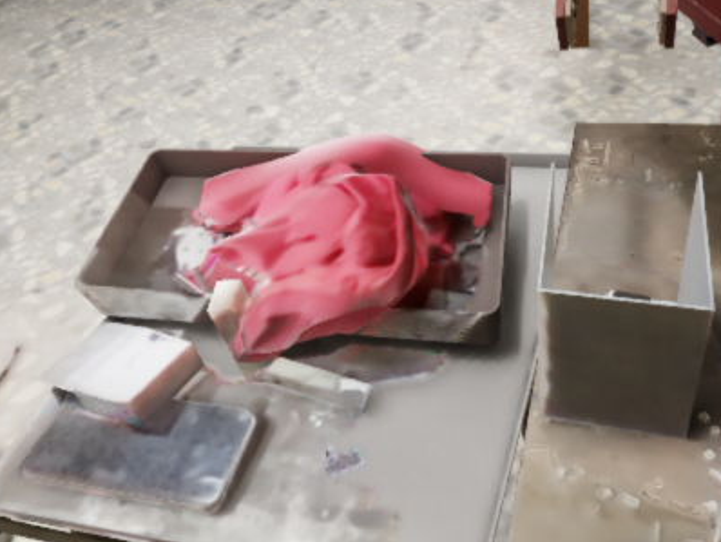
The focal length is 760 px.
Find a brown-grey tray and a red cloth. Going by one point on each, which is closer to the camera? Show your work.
Brown-grey tray: at (167, 185), depth ≈ 74.2 cm
Red cloth: at (345, 232), depth ≈ 50.4 cm
Compare the depths: 50.4 < 74.2
Closer: red cloth
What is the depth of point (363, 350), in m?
0.599
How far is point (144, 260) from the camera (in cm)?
66.9
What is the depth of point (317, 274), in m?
0.519
